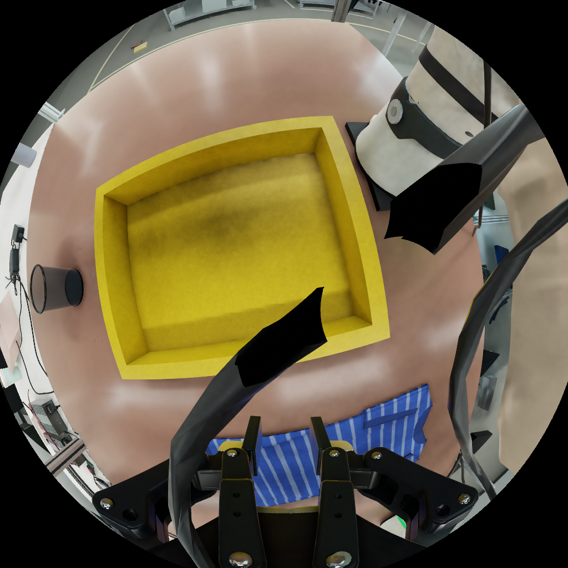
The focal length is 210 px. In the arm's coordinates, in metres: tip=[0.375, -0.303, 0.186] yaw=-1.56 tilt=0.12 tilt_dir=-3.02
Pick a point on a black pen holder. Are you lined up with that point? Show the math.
Black pen holder: pixel (66, 288)
Going straight down, the gripper lands at: (283, 347)
Error right in the image ≈ -0.400 m
Error up in the image ≈ 0.084 m
Image right, in the arm's axes = (cos(yaw), sin(yaw)) = (cos(-1.56), sin(-1.56)) = (0.011, -1.000)
Image up, in the arm's axes = (-sin(yaw), cos(yaw)) = (1.000, 0.011)
Move = error right × image right + error up × image up = -0.400 × (0.011, -1.000) + 0.084 × (1.000, 0.011) = (0.080, 0.401) m
Target = tip + move = (0.375, -0.303) + (0.080, 0.401) = (0.455, 0.098) m
Distance to move = √(0.080² + 0.401²) = 0.409 m
Lined up (within 0.02 m)? 0.409 ≥ 0.02, so no
